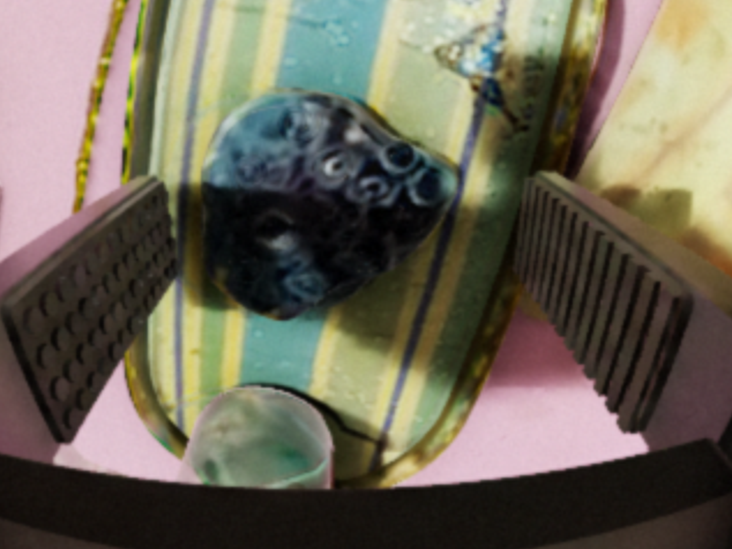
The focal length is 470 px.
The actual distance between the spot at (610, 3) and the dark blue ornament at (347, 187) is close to 9.0 cm.
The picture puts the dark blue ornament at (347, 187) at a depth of 10.3 cm.
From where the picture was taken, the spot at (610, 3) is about 10.2 cm away.
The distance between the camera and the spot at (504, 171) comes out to 11.8 cm.
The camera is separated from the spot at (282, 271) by 11.1 cm.
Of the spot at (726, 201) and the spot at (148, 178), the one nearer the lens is the spot at (148, 178).
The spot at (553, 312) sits 8.0 cm from the camera.
